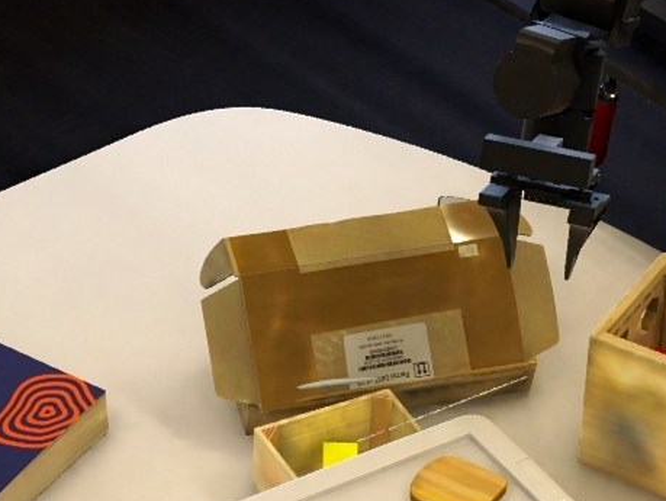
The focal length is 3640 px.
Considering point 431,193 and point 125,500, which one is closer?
point 125,500

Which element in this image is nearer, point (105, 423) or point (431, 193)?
point (105, 423)

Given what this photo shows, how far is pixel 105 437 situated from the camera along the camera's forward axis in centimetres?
317.8

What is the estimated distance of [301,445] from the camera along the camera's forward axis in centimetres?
313.0

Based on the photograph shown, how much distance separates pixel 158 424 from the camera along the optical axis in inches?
125.79

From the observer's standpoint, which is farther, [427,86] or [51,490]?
[427,86]

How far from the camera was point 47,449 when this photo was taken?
3.096 metres

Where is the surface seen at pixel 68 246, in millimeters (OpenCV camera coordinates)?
(-247, -4, 3399)

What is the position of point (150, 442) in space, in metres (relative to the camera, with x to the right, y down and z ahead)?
(-0.160, 0.168, 3.176)

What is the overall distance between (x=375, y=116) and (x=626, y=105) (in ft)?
1.125

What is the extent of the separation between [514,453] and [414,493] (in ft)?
0.330

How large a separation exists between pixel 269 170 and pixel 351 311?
35.8 centimetres

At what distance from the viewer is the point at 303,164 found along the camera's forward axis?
351.7cm

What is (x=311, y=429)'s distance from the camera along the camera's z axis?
3.125 m

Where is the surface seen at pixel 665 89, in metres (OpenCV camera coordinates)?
(0.307, -0.149, 3.380)

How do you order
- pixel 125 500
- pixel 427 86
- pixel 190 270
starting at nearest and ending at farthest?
pixel 125 500 < pixel 190 270 < pixel 427 86

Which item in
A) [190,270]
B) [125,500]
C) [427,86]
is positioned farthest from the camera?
[427,86]

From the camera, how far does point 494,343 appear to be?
3.208m

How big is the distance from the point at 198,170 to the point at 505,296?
42.0cm

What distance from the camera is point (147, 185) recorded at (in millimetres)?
3481

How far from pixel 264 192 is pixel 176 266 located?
0.145 m

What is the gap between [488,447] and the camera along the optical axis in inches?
118.04

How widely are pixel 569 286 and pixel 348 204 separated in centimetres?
23.7
